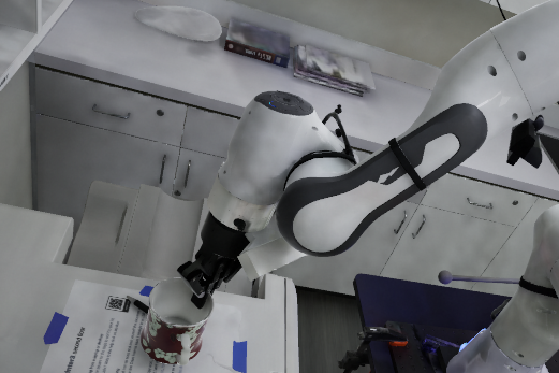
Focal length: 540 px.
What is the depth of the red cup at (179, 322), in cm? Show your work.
Real span ≈ 8.3 cm
Opposite edges: (148, 312), (203, 330)
Span in the image = √((203 - 148)² + (330 - 312)²) = 58 px
Depth = focal length · real span / span in the image = 540 · 8.3 / 58 = 77.3 cm
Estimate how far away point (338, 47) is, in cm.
224.4
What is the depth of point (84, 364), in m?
0.799
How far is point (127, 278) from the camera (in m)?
0.938
